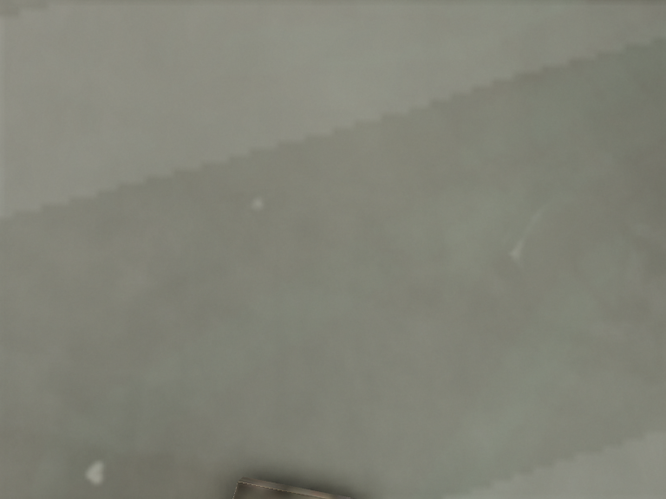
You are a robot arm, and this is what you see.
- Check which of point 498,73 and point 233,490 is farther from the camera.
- point 498,73
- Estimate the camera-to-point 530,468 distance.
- 11.7 centimeters
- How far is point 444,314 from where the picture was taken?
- 12.5 centimeters
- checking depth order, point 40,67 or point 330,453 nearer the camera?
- point 330,453
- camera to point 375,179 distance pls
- 13.4 centimeters
